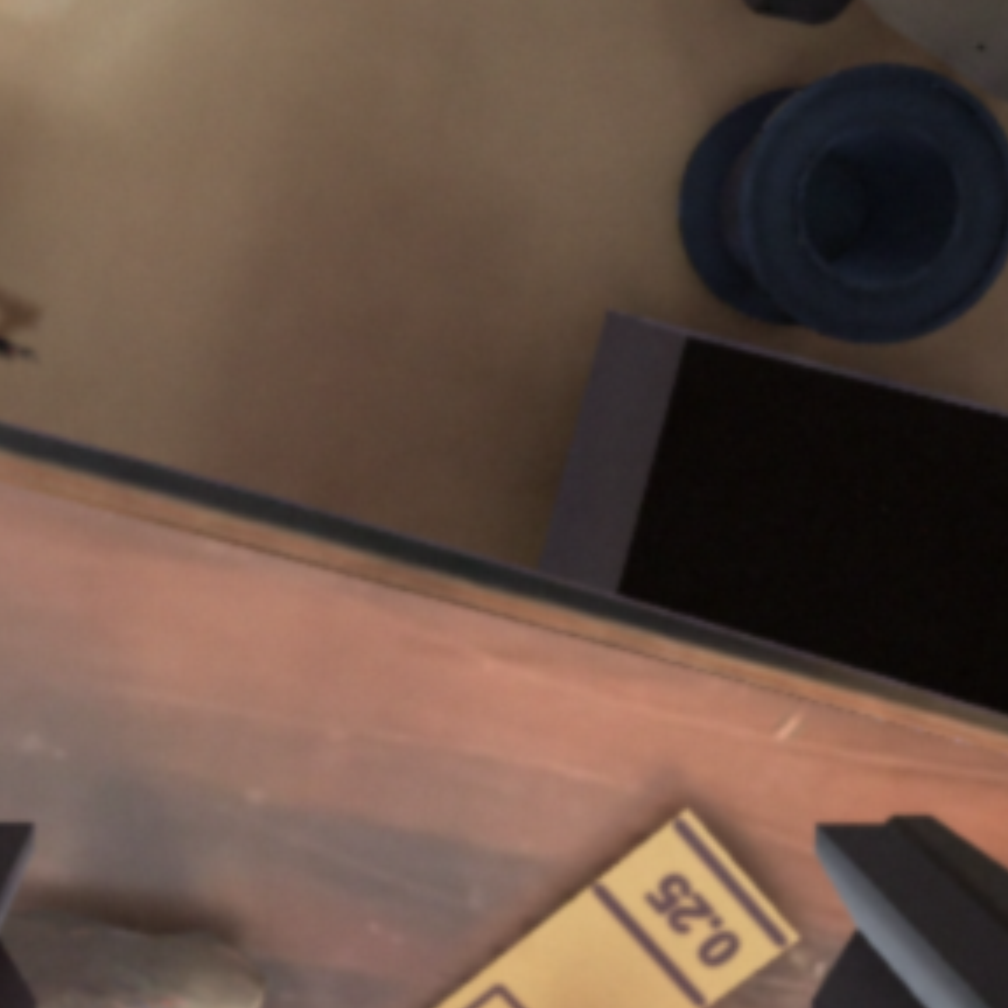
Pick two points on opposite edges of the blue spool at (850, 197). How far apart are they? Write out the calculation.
True span ≈ 14.8 cm
Edges: (850, 67), (850, 342)
Span in the image = 342 - 67 = 275 px
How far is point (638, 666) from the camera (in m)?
0.289
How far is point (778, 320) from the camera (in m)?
1.028
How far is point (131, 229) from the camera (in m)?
1.040
